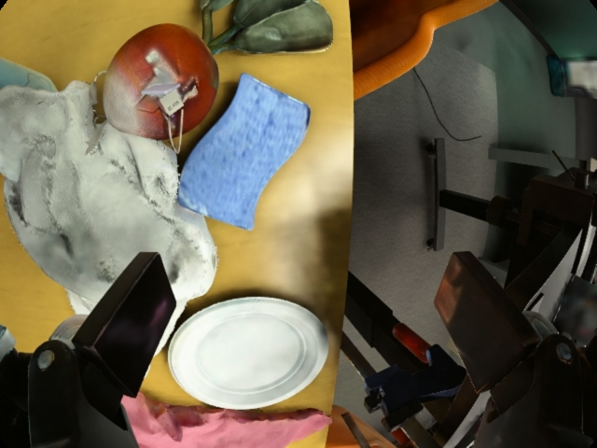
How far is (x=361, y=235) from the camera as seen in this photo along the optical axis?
3.757 ft

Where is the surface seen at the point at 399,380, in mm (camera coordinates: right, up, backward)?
(99, -152, -200)

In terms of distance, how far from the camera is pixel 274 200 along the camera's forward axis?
8.28 inches

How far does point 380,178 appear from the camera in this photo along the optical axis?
1096mm

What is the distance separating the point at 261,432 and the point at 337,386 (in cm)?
145.6

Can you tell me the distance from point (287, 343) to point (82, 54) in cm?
34.9

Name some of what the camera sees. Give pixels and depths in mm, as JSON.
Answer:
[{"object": "white plate", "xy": [253, 370], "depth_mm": 252}]

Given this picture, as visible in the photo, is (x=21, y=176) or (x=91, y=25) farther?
(x=91, y=25)

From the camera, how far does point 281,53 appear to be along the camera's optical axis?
0.581ft

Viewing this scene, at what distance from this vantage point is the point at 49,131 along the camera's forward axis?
0.10m

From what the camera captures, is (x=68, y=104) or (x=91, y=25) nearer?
(x=68, y=104)

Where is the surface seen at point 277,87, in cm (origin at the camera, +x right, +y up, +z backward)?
(-1.7, 11.1, -18.5)

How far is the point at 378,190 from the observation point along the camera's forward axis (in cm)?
111.0

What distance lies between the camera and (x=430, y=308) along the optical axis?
1.49 m

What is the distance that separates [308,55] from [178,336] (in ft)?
0.90

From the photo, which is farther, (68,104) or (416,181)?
(416,181)

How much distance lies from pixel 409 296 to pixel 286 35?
59.11 inches

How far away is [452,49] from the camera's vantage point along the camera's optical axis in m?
1.03
